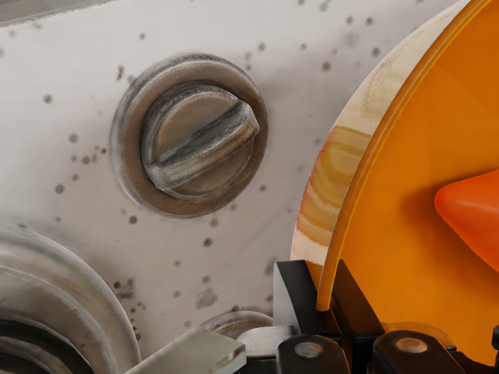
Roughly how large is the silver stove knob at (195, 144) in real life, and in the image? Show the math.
Real span ≈ 3.6 cm
Edge pixels: (171, 195), (223, 90)
Span in the image = √((223 − 171)² + (195 − 90)²) = 117 px
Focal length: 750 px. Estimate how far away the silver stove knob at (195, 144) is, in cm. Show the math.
Depth = focal length × real span ÷ span in the image = 750 × 3.6 ÷ 117 = 23.1 cm
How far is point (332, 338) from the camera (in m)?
0.13
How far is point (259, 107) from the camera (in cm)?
24.4
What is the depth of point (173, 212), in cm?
24.6
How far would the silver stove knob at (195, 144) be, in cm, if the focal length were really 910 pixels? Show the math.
Depth = focal length × real span ÷ span in the image = 910 × 3.6 ÷ 117 = 28.0 cm
